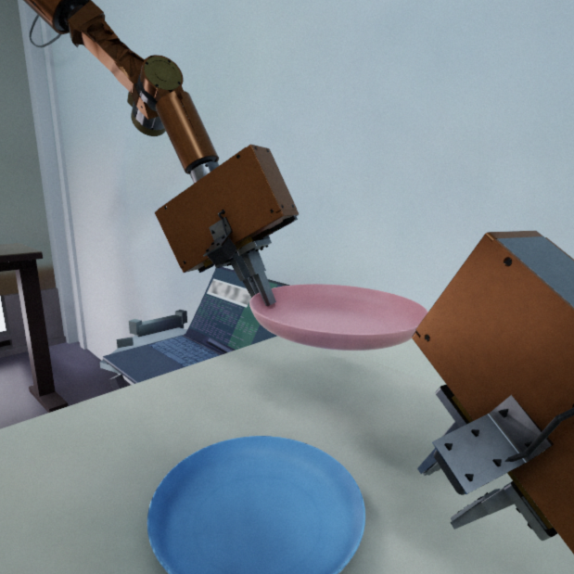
Operator: From this vantage point, how far off is point (350, 506) (millimetres)? Digits only.
Robot: 375
Operator: How much extra depth does point (399, 229) have over the pink plate at (382, 325) (millimetres)? Digits only.
Robot: 434
Operator: Give the range difference of point (548, 114) relative to the blue plate at (227, 550). Give it in millimetres. Digits only.
Robot: 332
Operator: Depth to point (310, 125), please. Give it in millimetres. Digits only.
Robot: 1025
Operator: Is the camera closer to point (159, 486) than to point (242, 80)? (Y/N)
Robot: Y
Operator: Report the depth value at point (173, 299). Give it in millimetres. Digits only.
Robot: 1666
